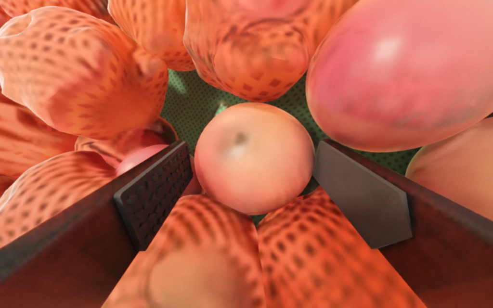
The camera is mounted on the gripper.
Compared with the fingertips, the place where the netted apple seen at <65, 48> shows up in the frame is higher.
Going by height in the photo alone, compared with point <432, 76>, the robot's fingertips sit lower.
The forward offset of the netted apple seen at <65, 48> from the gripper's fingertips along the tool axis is 12 millimeters.
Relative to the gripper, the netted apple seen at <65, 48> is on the left.
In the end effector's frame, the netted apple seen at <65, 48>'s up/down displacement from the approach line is 61 millimeters up.
